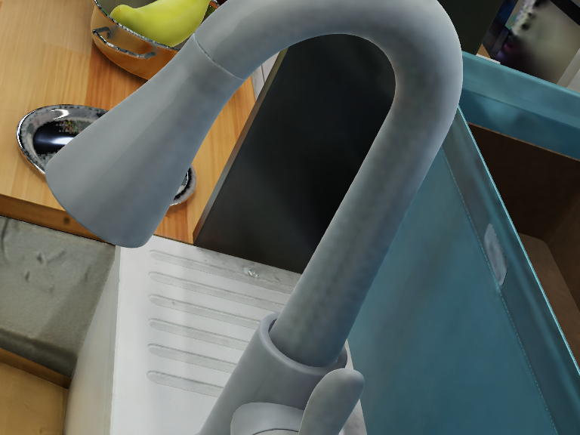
Estimate how far the point at (x=226, y=357) lies from the gray faucet at pixel (x=98, y=169) in the physical scene. Use inches. Round it. Approximately 8 inches
Figure out the depth difference between the point at (x=258, y=428) and the closer gray faucet at pixel (x=98, y=169)
Use inches. Round it. Approximately 3 inches
Which is nearest the camera out of the point at (x=365, y=367) and the point at (x=29, y=421)? The point at (x=365, y=367)
How far would I have to move to get from the point at (x=365, y=367) to the point at (x=29, y=421) in a straight line (inches)? Round it. Approximately 9 inches
Which sits closer to the camera, the point at (x=123, y=380) or the point at (x=177, y=200), in this frame? The point at (x=123, y=380)
Estimate the true distance between the point at (x=177, y=200) and the point at (x=258, y=428). Use inches. Round it. Approximately 9 inches
